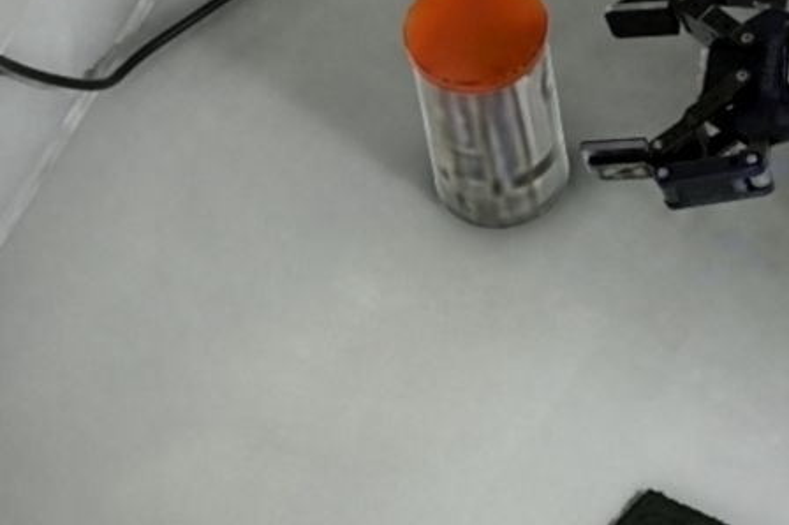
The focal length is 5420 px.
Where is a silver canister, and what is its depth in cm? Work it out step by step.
Location: (494, 184)
Edges: (429, 154), (561, 131)
Size in pixels = √((561 − 429)² + (154 − 131)²) = 134 px
Physical size ≈ 7.2 cm
Distance = focal length × physical size ÷ size in pixels = 5420 × 7.2 ÷ 134 = 291.2 cm
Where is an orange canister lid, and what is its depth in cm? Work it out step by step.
Location: (494, 9)
Edges: (403, 31), (547, 31)
Size in pixels = 547 − 403 = 144 px
Physical size ≈ 7.6 cm
Distance = focal length × physical size ÷ size in pixels = 5420 × 7.6 ÷ 144 = 286.1 cm
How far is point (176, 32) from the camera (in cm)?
301.6
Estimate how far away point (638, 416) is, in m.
2.86
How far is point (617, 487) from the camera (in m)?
2.84
